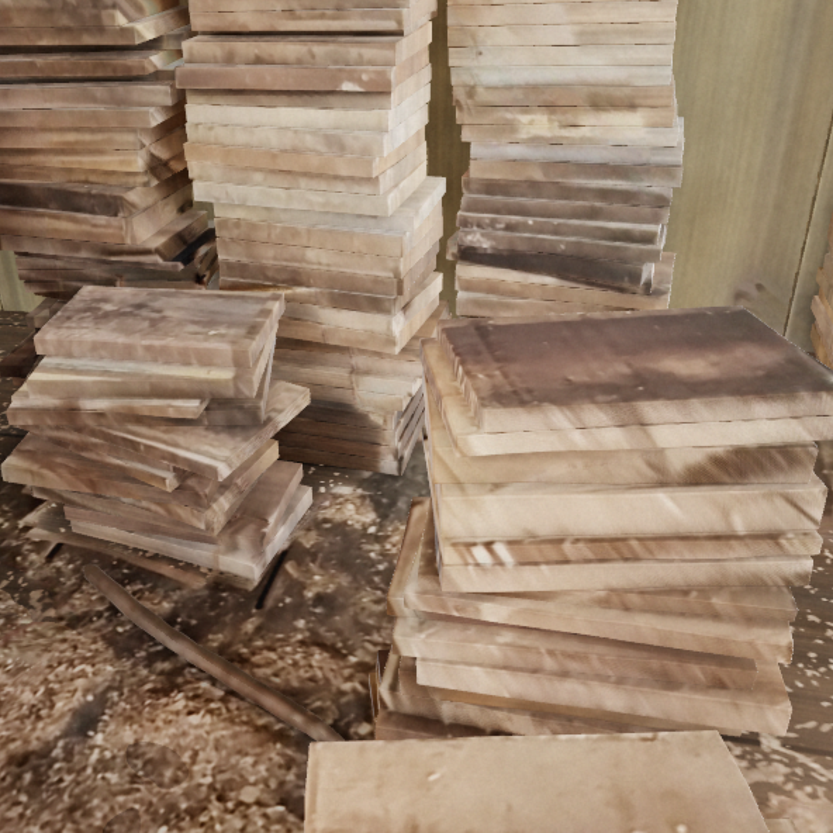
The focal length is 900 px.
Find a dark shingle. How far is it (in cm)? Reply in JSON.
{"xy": [570, 362], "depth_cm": 37.1}
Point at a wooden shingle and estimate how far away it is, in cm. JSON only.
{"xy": [573, 577], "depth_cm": 36.4}
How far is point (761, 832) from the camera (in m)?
0.287
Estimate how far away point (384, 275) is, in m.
0.611
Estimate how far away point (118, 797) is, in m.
0.451
